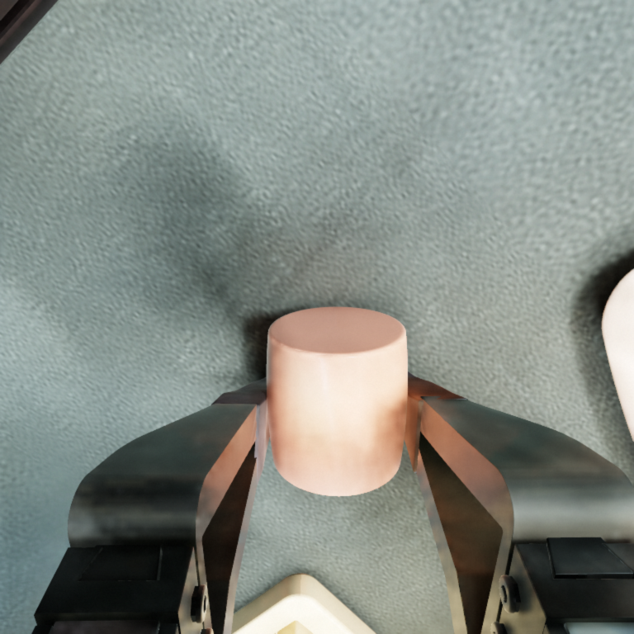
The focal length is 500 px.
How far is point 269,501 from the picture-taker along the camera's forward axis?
0.173 metres

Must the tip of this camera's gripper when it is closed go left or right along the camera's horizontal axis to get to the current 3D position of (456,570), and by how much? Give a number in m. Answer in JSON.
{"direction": "right", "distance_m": 0.025}

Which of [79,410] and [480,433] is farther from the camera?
[79,410]

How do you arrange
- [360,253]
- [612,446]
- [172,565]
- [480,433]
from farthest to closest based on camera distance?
[612,446] → [360,253] → [480,433] → [172,565]

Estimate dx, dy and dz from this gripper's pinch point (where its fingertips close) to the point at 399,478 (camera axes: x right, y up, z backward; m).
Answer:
(0.023, -0.035, -0.013)

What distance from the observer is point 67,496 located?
0.172 m

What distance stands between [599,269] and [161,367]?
135 millimetres

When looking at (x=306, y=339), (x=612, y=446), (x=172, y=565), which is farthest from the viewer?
(x=612, y=446)

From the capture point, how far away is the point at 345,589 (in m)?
0.187

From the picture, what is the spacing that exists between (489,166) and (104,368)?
0.129 meters

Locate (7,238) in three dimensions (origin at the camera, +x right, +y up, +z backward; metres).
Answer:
(-0.088, 0.022, -0.142)

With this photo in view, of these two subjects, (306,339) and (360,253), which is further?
(360,253)

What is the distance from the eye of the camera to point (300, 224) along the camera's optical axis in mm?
140

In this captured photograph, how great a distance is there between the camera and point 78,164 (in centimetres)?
13.5

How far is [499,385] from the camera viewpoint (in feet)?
0.517

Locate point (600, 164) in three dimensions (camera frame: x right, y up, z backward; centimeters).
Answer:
(7.7, 4.1, -13.5)

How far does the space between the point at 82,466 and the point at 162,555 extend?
109 mm

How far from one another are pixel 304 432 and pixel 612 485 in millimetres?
66

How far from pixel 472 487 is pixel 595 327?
0.276 ft

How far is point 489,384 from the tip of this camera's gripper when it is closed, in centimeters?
5.0

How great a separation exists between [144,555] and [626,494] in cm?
7.5

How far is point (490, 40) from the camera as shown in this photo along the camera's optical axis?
0.410 feet

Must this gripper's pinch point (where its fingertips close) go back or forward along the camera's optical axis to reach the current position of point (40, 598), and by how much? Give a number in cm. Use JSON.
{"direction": "forward", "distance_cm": 3.2}

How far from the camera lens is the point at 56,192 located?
0.451 feet

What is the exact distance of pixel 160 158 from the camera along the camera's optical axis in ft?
0.441

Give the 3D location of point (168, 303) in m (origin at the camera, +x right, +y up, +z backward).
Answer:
(-0.044, 0.004, -0.148)

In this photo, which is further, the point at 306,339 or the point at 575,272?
the point at 575,272
